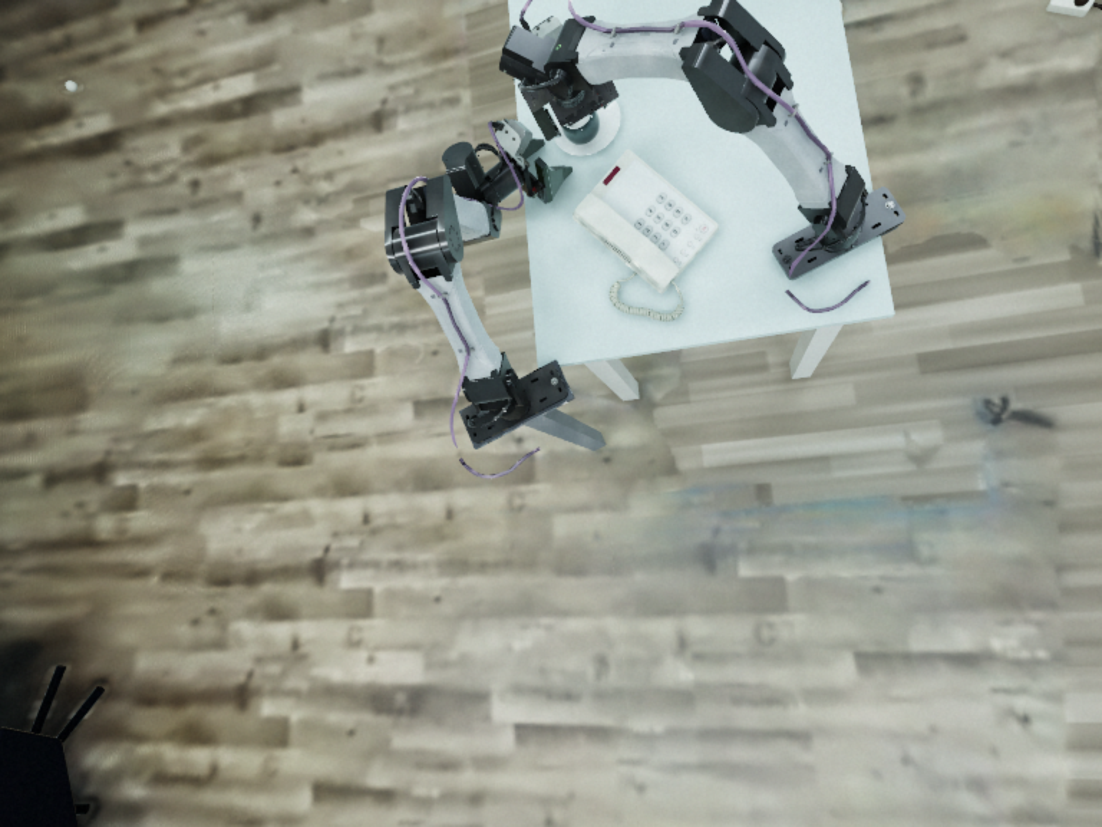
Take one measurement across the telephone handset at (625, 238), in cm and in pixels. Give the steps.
Real size ≈ 21.2 cm
Edges: (581, 201), (674, 280)
Size in the image = √((674 − 581)² + (280 − 201)²) = 122 px
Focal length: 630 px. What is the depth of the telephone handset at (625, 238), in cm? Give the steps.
Distance from the camera = focal length × real size ÷ size in the image = 630 × 21.2 ÷ 122 = 109.5 cm
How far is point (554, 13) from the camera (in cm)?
125.6
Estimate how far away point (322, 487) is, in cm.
211.6
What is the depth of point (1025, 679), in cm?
151.1
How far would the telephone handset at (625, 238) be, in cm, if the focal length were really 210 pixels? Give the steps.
Distance from the camera = focal length × real size ÷ size in the image = 210 × 21.2 ÷ 122 = 36.5 cm
